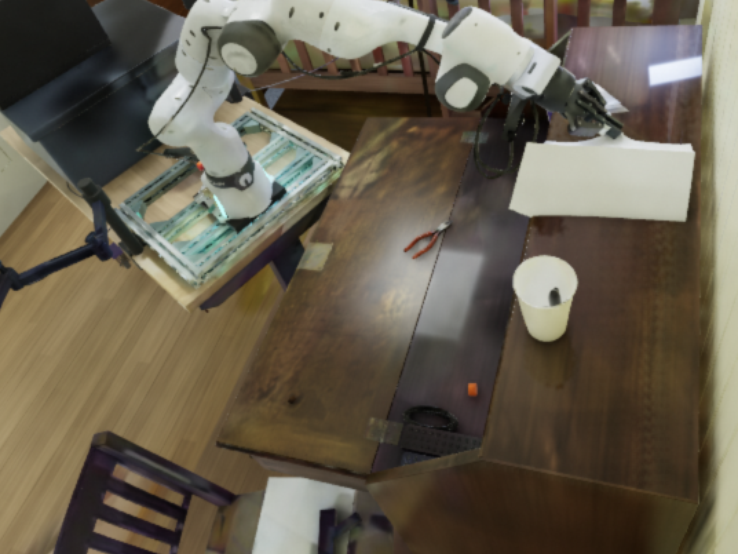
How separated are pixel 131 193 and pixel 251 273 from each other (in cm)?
49.4

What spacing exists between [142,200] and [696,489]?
155.3 cm

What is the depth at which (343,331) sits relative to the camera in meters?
1.366

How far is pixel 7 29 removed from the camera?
5.608 ft

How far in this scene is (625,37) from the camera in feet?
4.323

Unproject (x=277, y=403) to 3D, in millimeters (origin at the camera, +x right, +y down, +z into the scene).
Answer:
(-181, 250, 1306)

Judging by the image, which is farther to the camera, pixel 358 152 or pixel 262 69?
pixel 358 152

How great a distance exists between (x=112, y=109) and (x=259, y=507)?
1.156 m

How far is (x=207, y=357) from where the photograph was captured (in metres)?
2.432

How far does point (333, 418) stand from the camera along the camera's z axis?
4.097 feet

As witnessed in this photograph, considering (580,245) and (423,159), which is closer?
(580,245)

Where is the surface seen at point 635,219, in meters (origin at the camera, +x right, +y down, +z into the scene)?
(0.442, -0.095, 1.033)

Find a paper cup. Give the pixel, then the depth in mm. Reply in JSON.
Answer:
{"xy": [545, 325], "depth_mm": 897}

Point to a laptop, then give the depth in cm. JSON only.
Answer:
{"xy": [8, 51], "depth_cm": 173.8}

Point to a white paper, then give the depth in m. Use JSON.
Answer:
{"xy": [647, 170], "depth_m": 1.017}

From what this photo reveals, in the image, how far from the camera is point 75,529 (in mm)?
1214

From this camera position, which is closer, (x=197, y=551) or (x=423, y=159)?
(x=423, y=159)

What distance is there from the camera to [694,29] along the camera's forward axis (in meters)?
1.281

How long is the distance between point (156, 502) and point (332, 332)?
50.9 cm

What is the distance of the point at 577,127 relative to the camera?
1.060 metres
